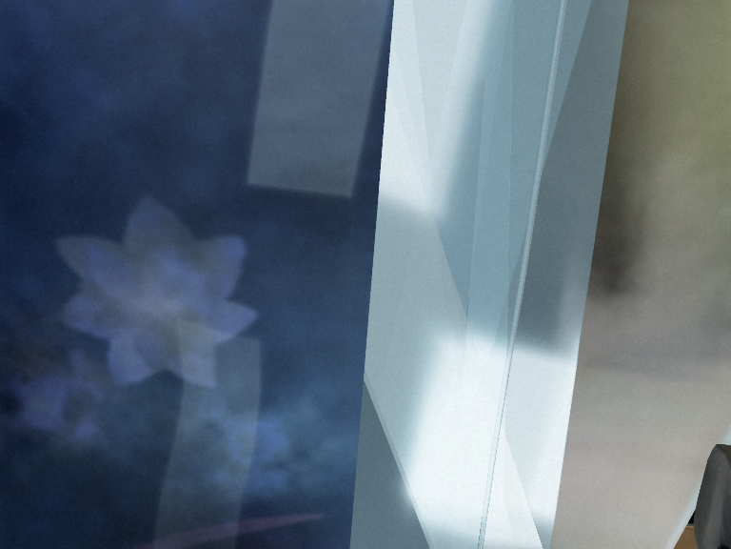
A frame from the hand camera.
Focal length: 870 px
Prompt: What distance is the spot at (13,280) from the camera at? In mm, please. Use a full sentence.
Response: From where the picture was taken, the spot at (13,280) is about 88 mm away.

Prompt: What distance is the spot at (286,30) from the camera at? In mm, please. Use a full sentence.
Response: From where the picture was taken, the spot at (286,30) is about 77 mm away.

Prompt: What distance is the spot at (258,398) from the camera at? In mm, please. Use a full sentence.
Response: From where the picture was taken, the spot at (258,398) is about 96 mm away.

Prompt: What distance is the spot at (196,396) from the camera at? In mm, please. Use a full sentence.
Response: From where the picture was taken, the spot at (196,396) is about 96 mm away.

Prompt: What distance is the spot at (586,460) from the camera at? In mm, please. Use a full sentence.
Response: From where the picture was taken, the spot at (586,460) is about 136 mm away.

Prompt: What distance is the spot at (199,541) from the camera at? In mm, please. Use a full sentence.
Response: From where the picture was taken, the spot at (199,541) is about 107 mm away.

